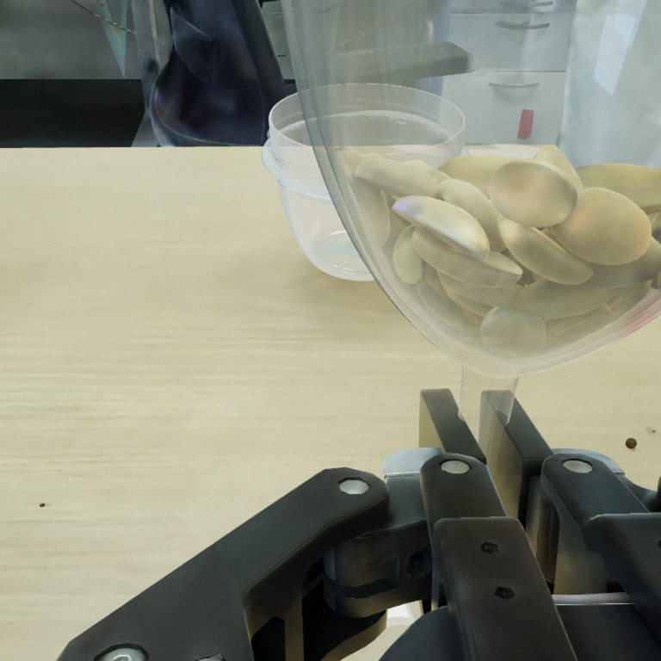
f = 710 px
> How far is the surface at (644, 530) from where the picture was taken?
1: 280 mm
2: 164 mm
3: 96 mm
3
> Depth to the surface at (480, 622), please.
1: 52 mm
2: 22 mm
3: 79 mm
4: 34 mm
3
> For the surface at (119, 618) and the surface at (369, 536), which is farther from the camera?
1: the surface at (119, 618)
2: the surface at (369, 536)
2
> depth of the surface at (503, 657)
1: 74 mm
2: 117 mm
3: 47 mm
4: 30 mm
1
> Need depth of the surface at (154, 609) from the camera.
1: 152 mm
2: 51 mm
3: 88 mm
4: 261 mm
3
